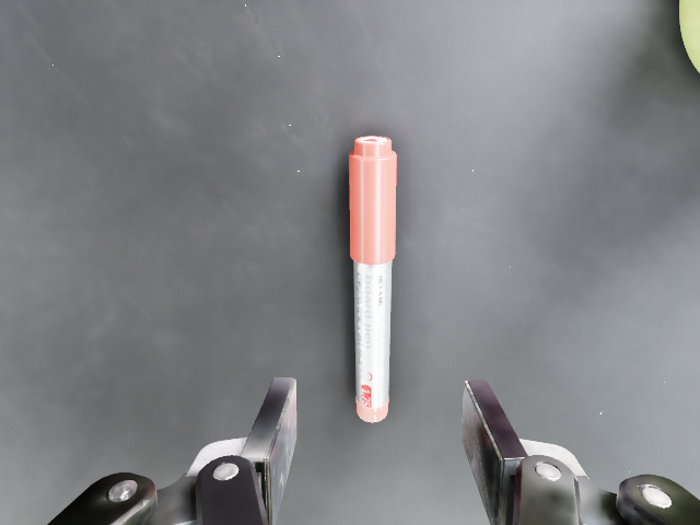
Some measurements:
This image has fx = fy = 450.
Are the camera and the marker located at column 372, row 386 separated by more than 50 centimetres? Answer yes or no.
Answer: No.
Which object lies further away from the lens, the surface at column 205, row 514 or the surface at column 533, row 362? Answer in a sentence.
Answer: My answer is the surface at column 533, row 362.
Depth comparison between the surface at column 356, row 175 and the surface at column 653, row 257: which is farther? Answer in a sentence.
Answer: The surface at column 653, row 257 is deeper.
